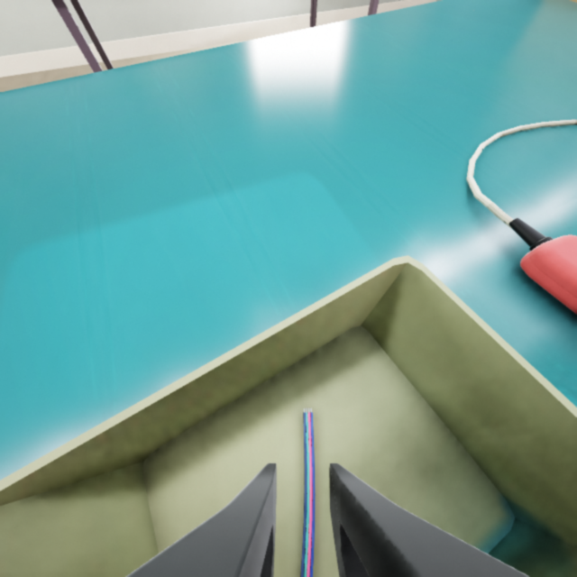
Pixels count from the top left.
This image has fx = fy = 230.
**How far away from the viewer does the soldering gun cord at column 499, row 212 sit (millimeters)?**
181 millimeters.

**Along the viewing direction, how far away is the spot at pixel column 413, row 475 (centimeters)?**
11.6 centimeters.

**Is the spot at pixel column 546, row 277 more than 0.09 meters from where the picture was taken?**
Yes.

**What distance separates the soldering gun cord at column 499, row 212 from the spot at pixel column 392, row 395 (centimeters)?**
16.6 centimeters.

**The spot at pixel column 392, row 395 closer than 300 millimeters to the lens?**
Yes.

